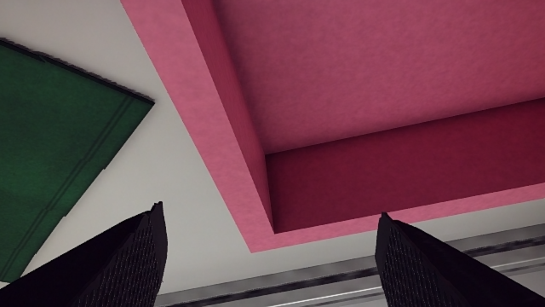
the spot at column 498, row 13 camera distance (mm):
284
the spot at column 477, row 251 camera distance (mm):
530
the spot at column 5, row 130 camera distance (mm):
316
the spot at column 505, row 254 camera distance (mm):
510
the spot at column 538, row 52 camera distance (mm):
313
